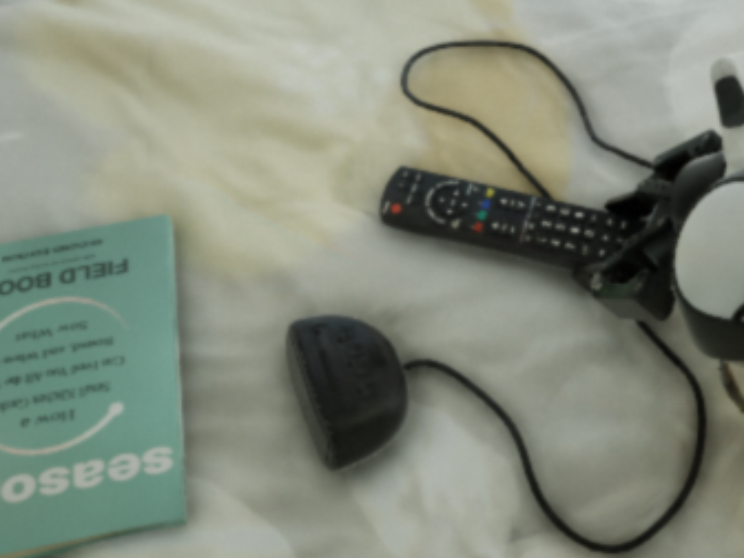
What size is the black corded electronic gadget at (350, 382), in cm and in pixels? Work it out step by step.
Actual size ≈ 9.8 cm
Edges: (327, 314), (374, 453)
Size in pixels = √((374 - 327)² + (453 - 314)²) = 147 px
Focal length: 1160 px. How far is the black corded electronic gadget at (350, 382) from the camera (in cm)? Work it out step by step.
Depth = focal length · actual size / size in pixels = 1160 · 9.8 / 147 = 77.3 cm
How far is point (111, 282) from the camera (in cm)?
80.3
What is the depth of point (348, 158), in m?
0.903
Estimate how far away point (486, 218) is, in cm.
84.4
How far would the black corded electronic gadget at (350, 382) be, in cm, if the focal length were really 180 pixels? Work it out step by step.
Depth = focal length · actual size / size in pixels = 180 · 9.8 / 147 = 12.0 cm
